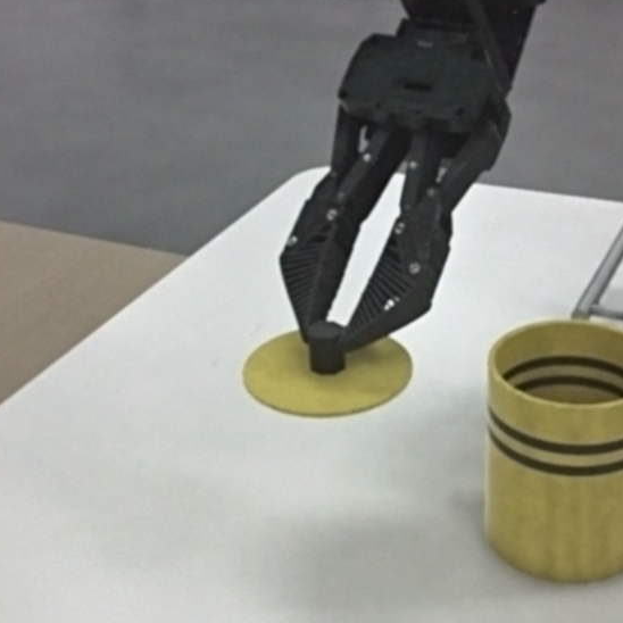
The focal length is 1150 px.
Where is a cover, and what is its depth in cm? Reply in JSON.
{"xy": [365, 375], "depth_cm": 58.4}
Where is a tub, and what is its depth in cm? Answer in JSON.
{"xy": [564, 484], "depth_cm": 54.2}
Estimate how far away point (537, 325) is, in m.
0.590
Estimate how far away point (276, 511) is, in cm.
62.8
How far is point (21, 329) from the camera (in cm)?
241.8
